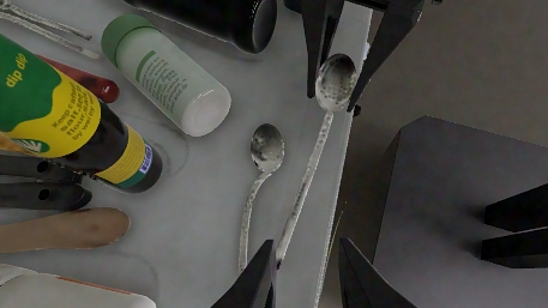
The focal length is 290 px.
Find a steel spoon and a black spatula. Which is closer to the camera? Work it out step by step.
Steel spoon: at (266, 149), depth ≈ 27.7 cm
Black spatula: at (76, 193), depth ≈ 25.1 cm
Comparison: 25.1 < 27.7
Closer: black spatula
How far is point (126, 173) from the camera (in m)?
0.224
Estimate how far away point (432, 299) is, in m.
0.713
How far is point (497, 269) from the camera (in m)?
0.738
